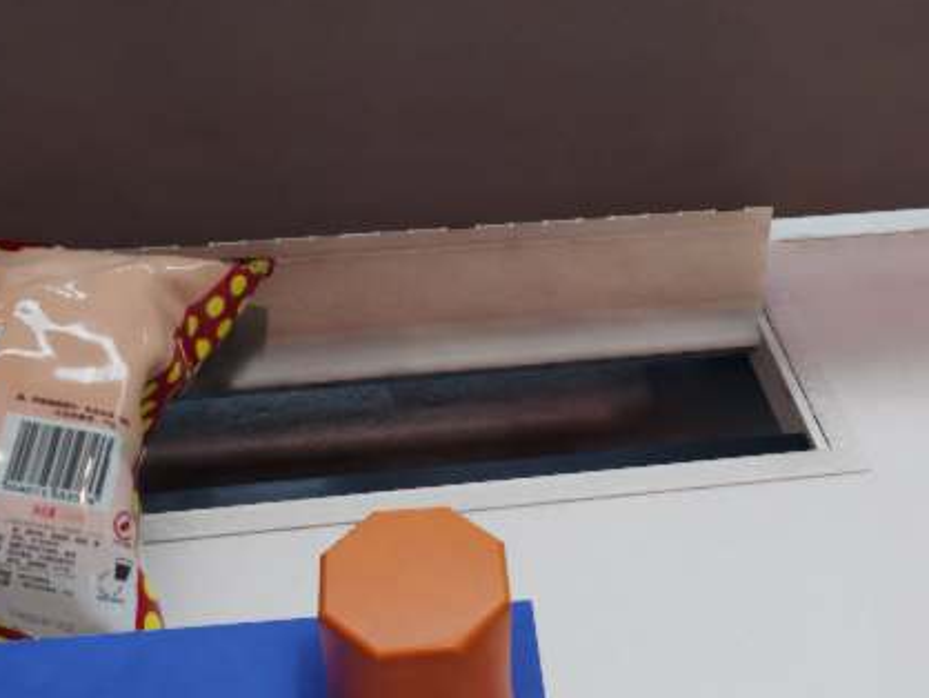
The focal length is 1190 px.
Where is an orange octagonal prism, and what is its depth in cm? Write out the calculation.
Location: (423, 696)
Endpoints: (322, 654), (511, 642)
Size in the image = √((511 - 322)² + (654 - 642)²) = 189 px
True size ≈ 2.0 cm
Depth = focal length × true size / size in the image = 1190 × 2.0 / 189 = 12.6 cm
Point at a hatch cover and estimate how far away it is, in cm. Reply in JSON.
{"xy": [554, 310], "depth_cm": 54.3}
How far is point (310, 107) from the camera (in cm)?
50.5
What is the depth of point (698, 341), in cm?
55.2
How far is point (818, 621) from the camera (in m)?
0.428
